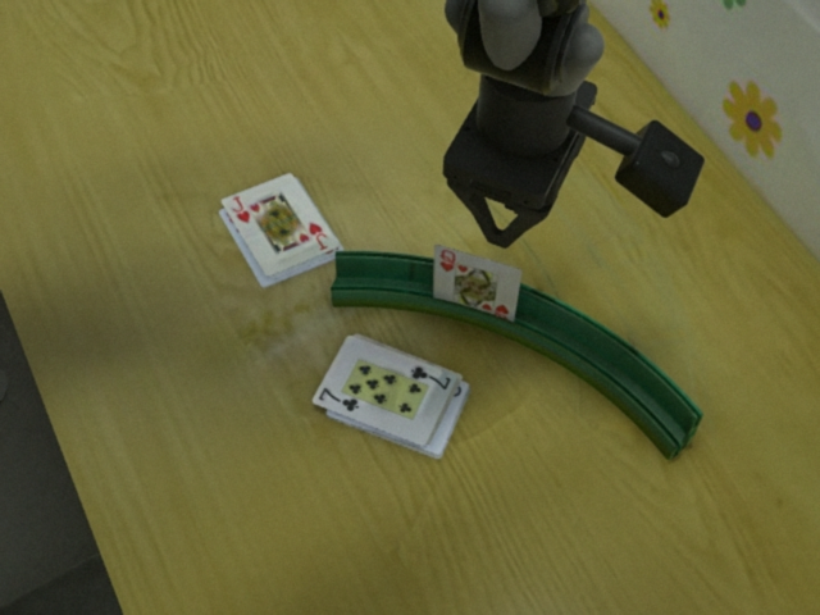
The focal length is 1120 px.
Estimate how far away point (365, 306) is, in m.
0.843
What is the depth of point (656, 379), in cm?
76.9
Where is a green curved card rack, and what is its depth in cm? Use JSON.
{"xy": [406, 290], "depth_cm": 83.2}
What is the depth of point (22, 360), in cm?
167.1
